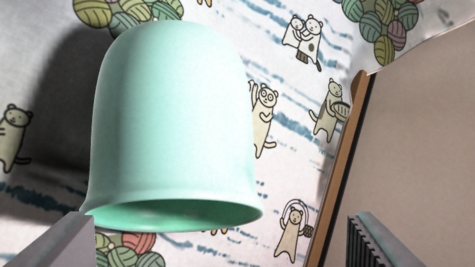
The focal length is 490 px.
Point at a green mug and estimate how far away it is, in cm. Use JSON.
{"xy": [168, 116], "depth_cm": 20.4}
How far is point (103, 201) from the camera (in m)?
0.196
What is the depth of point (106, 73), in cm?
22.5
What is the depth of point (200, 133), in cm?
20.5
